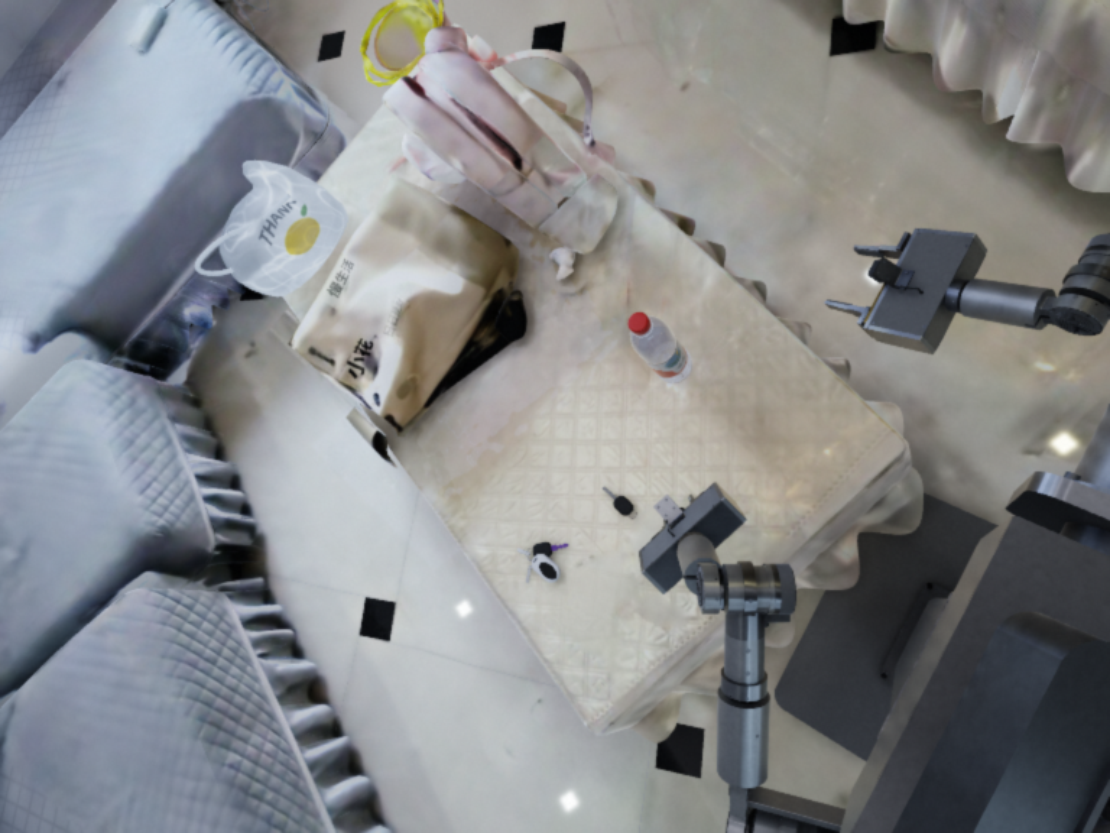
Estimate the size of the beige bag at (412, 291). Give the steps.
True span ≈ 41.9 cm
Opposite edges: (345, 394), (466, 212)
Span in the image = √((466 - 345)² + (394 - 212)²) = 219 px
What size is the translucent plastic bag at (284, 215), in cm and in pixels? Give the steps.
True span ≈ 26.1 cm
Opposite edges: (250, 287), (304, 176)
Span in the image = √((304 - 250)² + (287 - 176)²) = 123 px
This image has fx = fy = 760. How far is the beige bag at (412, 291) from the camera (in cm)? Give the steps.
Distance from the camera = focal length × true span / span in the image = 760 × 41.9 / 219 = 145.4 cm
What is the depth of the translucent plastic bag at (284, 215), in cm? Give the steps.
Distance from the camera = focal length × true span / span in the image = 760 × 26.1 / 123 = 161.3 cm
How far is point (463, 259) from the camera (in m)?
1.359
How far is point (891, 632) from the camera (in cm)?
138.5
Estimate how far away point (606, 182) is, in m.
1.373
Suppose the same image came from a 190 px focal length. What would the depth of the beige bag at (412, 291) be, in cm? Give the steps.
Distance from the camera = focal length × true span / span in the image = 190 × 41.9 / 219 = 36.4 cm
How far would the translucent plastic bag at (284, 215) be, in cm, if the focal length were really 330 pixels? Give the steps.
Distance from the camera = focal length × true span / span in the image = 330 × 26.1 / 123 = 70.0 cm
